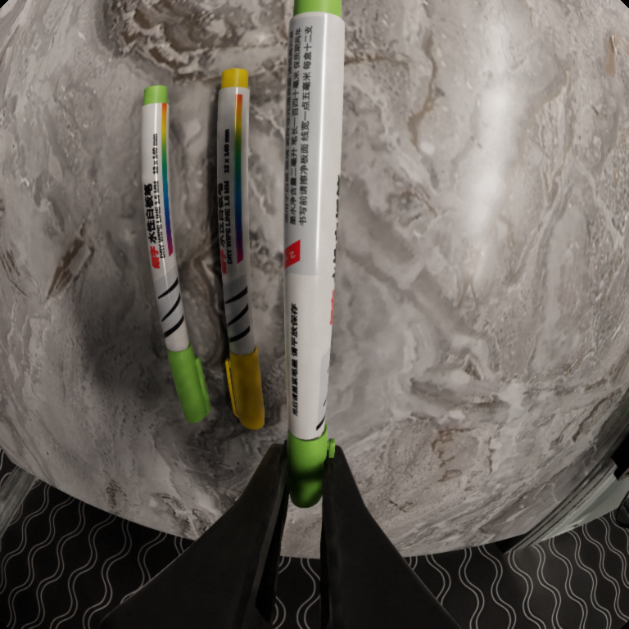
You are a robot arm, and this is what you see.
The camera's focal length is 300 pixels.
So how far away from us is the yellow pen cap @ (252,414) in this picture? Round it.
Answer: Estimated at 12 centimetres.
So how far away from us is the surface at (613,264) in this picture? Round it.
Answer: Estimated at 10 centimetres.
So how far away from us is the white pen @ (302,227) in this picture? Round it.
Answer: Estimated at 5 centimetres.
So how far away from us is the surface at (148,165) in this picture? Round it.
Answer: Estimated at 8 centimetres.
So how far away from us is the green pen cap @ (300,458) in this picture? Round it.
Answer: Estimated at 8 centimetres.
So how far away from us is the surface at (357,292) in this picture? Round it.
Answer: Estimated at 11 centimetres.
